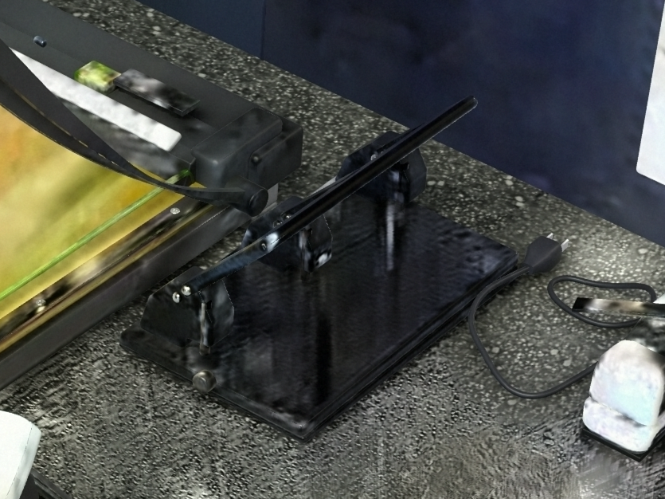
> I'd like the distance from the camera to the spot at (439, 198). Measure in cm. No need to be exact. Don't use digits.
One hundred ninety-two centimetres.
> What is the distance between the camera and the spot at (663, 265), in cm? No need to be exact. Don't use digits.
One hundred eighty-seven centimetres.
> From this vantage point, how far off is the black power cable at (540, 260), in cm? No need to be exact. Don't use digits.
One hundred eighty-four centimetres.
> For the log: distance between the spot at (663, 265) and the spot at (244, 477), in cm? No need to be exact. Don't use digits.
Thirty-eight centimetres.
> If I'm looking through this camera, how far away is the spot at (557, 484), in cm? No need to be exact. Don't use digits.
One hundred sixty-eight centimetres.
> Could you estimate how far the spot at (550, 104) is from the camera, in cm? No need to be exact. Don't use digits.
One hundred eighty-nine centimetres.
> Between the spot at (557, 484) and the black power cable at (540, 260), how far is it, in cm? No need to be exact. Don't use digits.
Twenty-one centimetres.
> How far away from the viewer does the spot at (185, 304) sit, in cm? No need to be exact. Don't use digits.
One hundred seventy-one centimetres.
